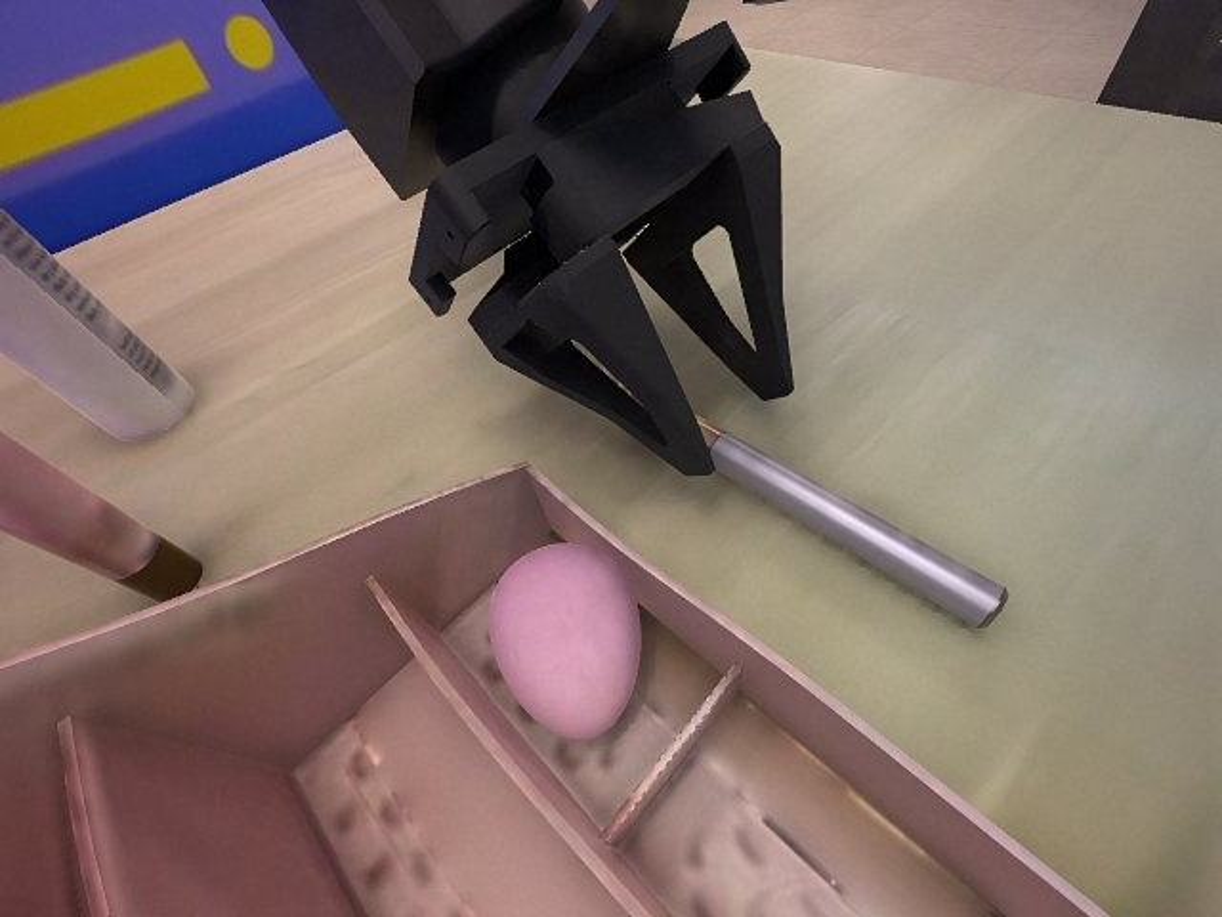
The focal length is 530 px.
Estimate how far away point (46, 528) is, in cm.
15.4
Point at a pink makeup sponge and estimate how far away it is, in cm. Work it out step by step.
Location: (583, 625)
Opposite edges: (565, 542), (565, 736)
Apparent size = 736 − 542 = 194 px
Actual size ≈ 4.7 cm
Distance = focal length × actual size / apparent size = 530 × 4.7 / 194 = 12.8 cm
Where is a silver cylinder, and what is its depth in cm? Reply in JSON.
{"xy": [948, 579], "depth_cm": 14.7}
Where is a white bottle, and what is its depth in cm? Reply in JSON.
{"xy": [63, 339], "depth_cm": 21.3}
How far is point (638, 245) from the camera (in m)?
0.192
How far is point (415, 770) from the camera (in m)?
0.146
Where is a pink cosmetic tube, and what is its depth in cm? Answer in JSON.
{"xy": [115, 539], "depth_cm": 17.0}
